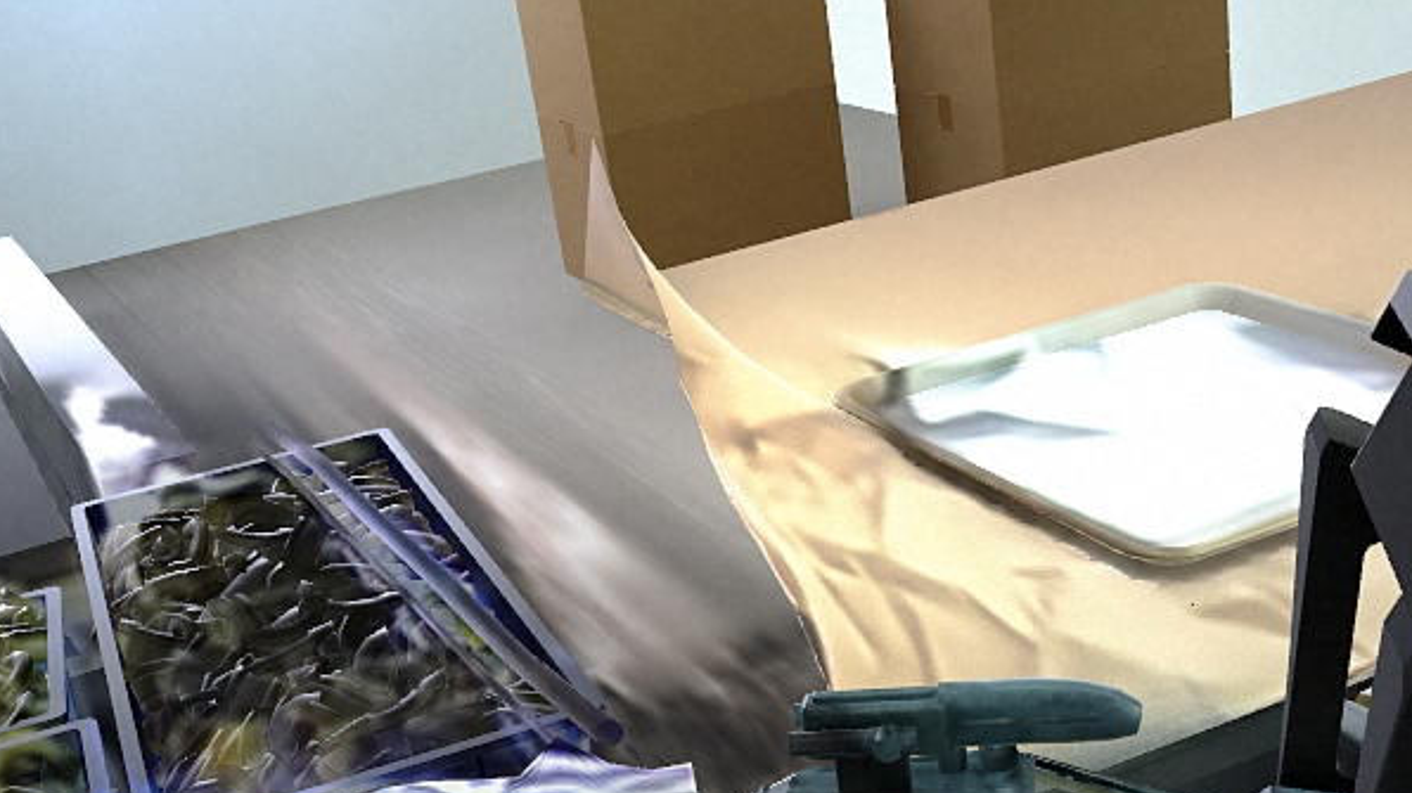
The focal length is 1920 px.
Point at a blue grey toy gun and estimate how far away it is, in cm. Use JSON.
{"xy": [1010, 716], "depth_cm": 32.8}
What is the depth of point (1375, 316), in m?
1.179
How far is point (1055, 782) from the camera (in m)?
0.354
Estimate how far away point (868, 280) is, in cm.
140.8
